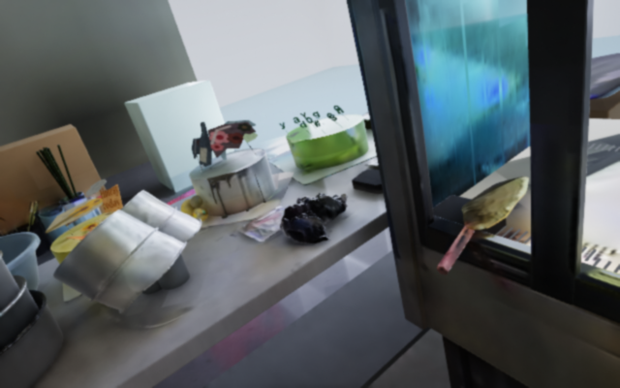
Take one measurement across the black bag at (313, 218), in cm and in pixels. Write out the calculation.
Physical size ≈ 10.5 cm
Endpoints: (282, 218), (336, 218)
Size in the image = 336 - 282 = 54 px
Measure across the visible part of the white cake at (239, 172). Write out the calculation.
Physical size ≈ 26.5 cm
Endpoints: (231, 224), (249, 120)
Size in the image = sqrt((249 - 231)^2 + (224 - 120)^2) = 106 px
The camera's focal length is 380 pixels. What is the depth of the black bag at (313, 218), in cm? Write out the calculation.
Distance from the camera = focal length * physical size / size in the image = 380 * 10.5 / 54 = 73.9 cm
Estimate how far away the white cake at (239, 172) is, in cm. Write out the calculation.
Distance from the camera = focal length * physical size / size in the image = 380 * 26.5 / 106 = 95.0 cm
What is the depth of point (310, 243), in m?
0.697
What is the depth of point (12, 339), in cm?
52.8
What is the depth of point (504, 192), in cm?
66.2
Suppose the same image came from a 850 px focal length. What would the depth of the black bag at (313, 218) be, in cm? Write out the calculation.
Distance from the camera = focal length * physical size / size in the image = 850 * 10.5 / 54 = 165.3 cm
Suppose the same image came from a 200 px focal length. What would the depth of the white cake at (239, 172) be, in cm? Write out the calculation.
Distance from the camera = focal length * physical size / size in the image = 200 * 26.5 / 106 = 50.0 cm
